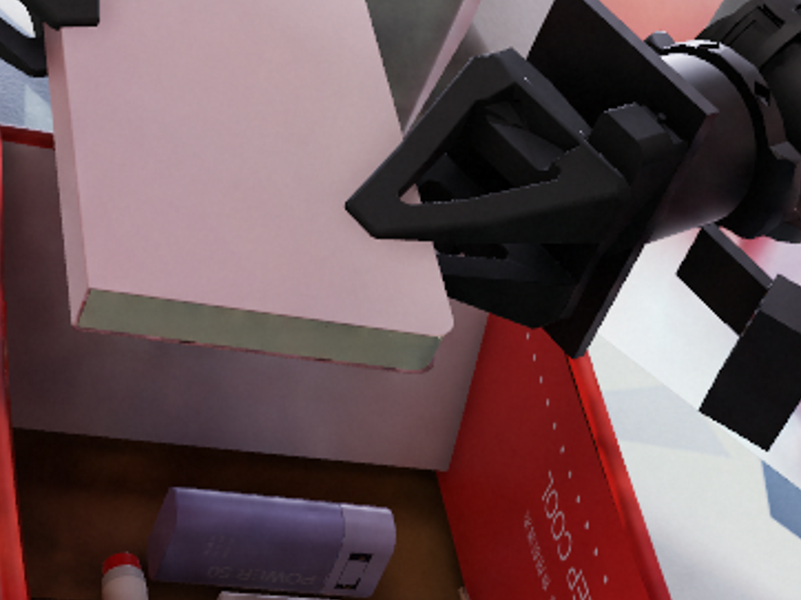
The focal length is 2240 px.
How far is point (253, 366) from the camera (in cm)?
82.9
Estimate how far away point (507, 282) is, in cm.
65.5
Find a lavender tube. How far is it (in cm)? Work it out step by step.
Pixel: (184, 547)
Edges: (150, 532), (393, 552)
Span in the image = √((393 - 150)² + (552 - 532)²) = 244 px
True span ≈ 8.8 cm
Distance from the camera = focal length · true span / span in the image = 2240 · 8.8 / 244 = 80.8 cm
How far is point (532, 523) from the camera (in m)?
0.797
